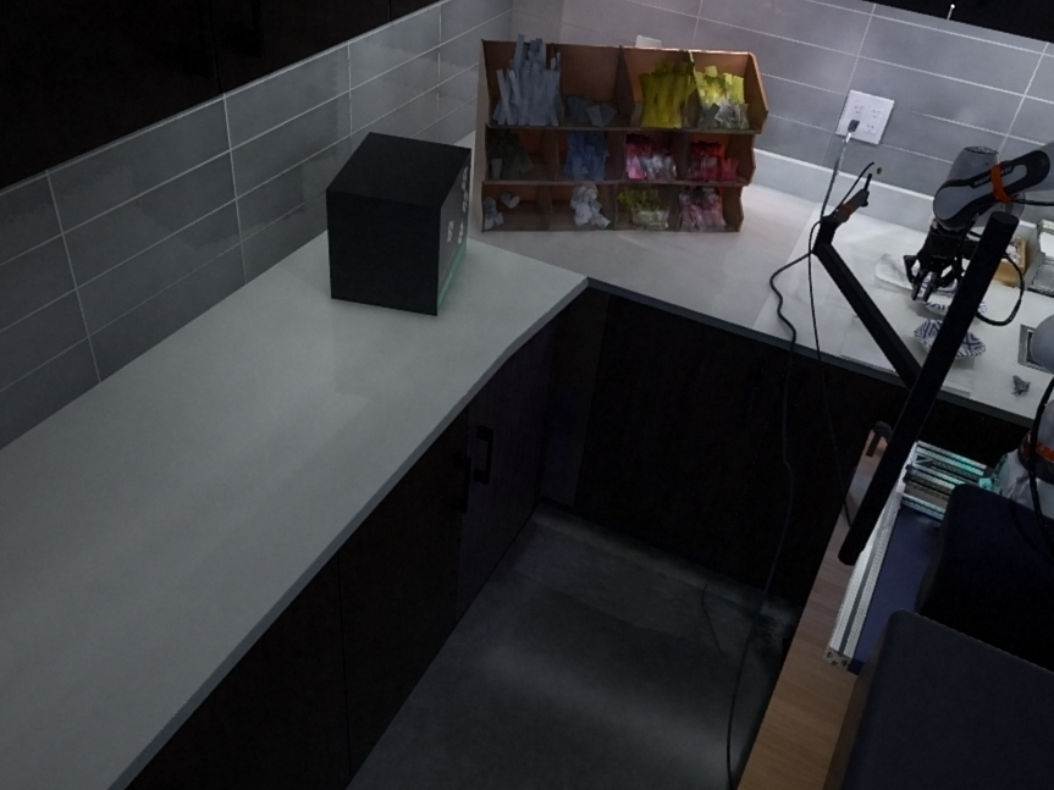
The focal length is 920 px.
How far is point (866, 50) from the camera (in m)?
2.354
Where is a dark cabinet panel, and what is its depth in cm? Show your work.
Location: (679, 443)
Edges: (592, 404), (755, 458)
Apparent size = √((755 − 592)² + (458 − 404)²) = 172 px
Actual size ≈ 43.5 cm
Depth = focal length × actual size / apparent size = 920 × 43.5 / 172 = 232.7 cm
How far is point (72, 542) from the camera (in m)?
1.382
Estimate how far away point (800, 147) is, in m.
2.561
